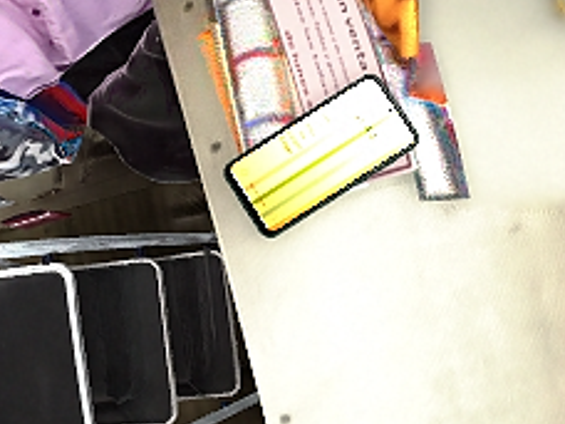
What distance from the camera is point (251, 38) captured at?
1.823 feet

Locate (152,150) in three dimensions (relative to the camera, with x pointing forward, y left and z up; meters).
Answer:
(0.901, 0.200, 0.098)

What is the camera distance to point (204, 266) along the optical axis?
140.1cm

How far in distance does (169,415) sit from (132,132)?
607mm

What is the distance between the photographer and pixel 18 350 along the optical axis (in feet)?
3.06

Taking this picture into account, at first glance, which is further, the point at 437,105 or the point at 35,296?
the point at 35,296

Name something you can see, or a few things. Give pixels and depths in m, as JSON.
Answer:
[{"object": "smartphone", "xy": [345, 135], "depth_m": 0.530}]

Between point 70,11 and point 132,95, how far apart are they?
16.9 centimetres

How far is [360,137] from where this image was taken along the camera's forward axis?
529mm

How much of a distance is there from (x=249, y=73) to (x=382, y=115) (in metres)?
0.13

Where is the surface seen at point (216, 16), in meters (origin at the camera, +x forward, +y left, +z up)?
(0.561, 0.060, 0.194)

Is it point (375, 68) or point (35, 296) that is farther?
point (35, 296)

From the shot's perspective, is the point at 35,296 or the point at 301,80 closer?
the point at 301,80

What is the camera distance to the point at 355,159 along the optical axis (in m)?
0.53

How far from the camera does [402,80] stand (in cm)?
54.3

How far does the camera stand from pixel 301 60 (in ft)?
1.80

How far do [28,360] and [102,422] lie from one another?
29.6cm

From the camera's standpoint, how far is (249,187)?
1.745 ft
